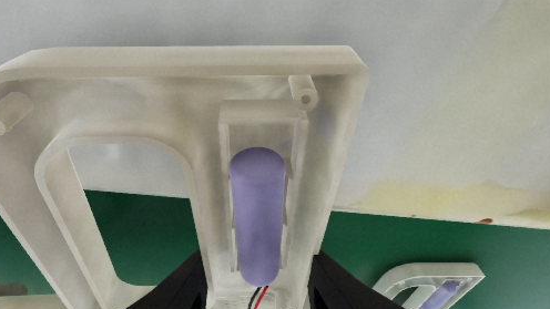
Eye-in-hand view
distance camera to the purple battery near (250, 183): 7 centimeters
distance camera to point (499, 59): 10 centimeters
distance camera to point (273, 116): 7 centimeters
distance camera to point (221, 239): 11 centimeters
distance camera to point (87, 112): 7 centimeters
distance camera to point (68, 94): 7 centimeters
